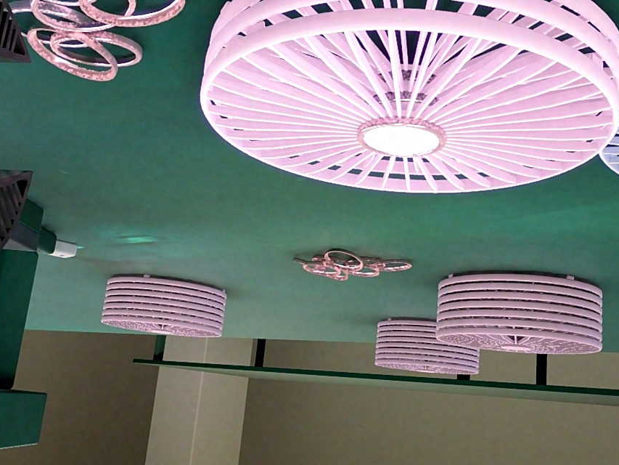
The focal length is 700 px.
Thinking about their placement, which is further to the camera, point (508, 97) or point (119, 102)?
point (119, 102)

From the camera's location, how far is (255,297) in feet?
2.880

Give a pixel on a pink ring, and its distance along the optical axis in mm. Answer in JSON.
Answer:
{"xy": [96, 77], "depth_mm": 261}

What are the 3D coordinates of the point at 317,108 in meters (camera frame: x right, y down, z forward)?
(0.003, -0.042, 0.235)

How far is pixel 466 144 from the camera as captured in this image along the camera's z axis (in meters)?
0.249

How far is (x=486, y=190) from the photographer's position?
1.240 feet

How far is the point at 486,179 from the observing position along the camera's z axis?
11.54 inches

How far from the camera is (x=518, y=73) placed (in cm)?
19.9

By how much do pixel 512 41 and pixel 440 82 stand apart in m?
0.031

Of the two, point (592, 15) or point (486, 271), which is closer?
point (592, 15)

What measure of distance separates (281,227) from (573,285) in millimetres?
245

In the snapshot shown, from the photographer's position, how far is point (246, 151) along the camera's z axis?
28.3 cm

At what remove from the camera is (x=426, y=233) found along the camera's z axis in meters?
0.481

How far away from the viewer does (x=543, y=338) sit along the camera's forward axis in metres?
0.556

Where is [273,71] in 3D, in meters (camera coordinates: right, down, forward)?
(-0.011, -0.048, 0.210)

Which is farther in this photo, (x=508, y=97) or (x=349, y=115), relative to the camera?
(x=349, y=115)

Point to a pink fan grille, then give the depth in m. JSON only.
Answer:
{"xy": [483, 123], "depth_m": 0.230}

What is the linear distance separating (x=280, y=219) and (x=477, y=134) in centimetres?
25.8

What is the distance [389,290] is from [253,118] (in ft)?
1.637
